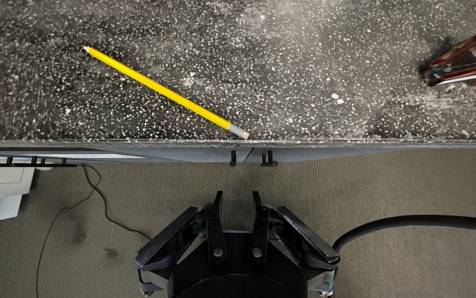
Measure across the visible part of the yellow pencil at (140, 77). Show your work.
True size ≈ 18.9 cm
Endpoints: (80, 45), (248, 136)
Size in pixels = sqrt((248 - 80)^2 + (136 - 45)^2) = 191 px
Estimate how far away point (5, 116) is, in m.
0.134
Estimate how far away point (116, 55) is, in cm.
14.1
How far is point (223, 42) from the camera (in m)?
0.142
